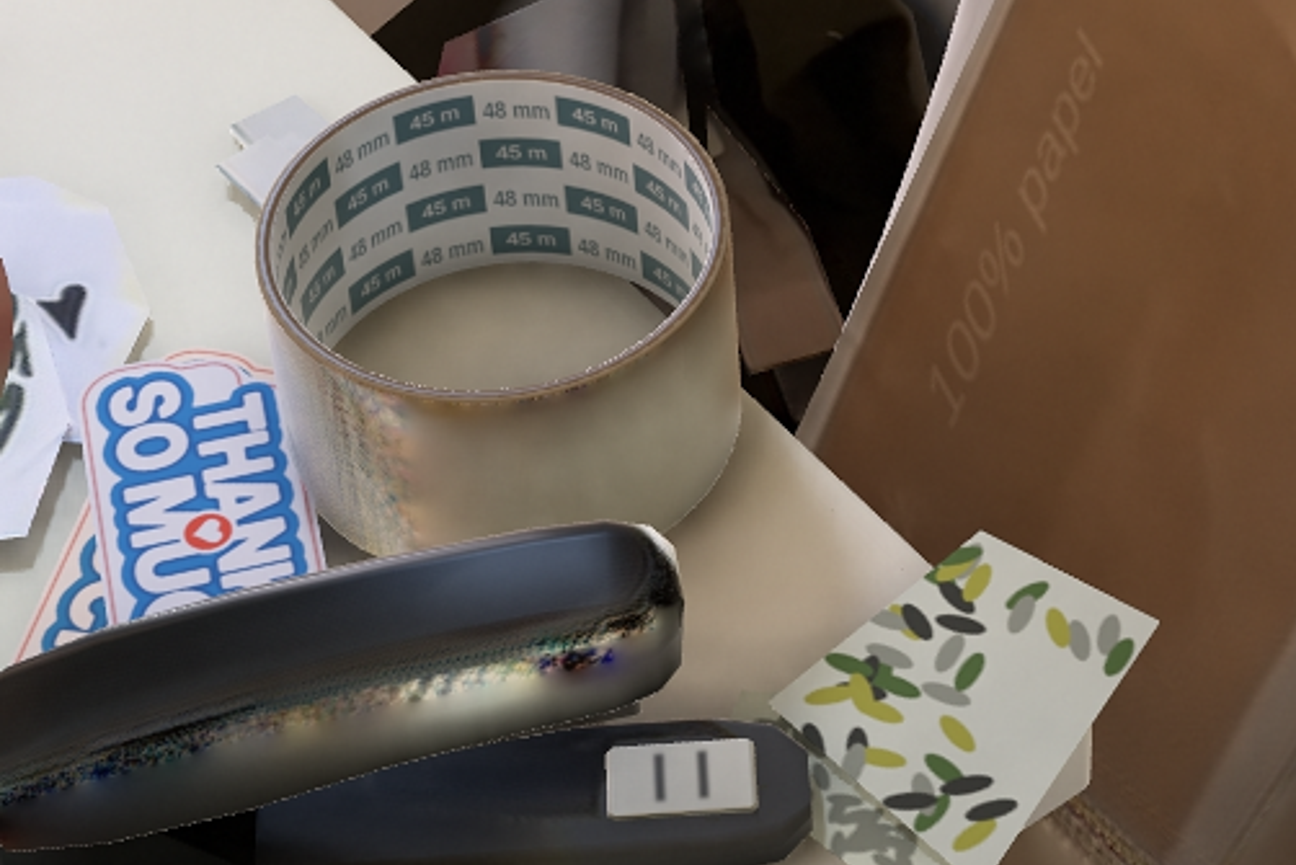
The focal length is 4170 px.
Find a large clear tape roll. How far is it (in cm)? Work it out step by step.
Location: (352, 427)
Edge pixels: (266, 327), (735, 288)
Span in pixels = √((735 - 266)² + (327 - 288)²) = 471 px
True span ≈ 7.9 cm
Distance = focal length · true span / span in pixels = 4170 · 7.9 / 471 = 69.9 cm
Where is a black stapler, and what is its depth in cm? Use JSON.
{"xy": [354, 739], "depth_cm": 64.0}
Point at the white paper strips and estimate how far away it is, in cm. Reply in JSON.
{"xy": [293, 114], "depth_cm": 79.9}
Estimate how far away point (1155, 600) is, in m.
0.85
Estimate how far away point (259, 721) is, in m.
0.64
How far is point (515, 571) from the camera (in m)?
0.64
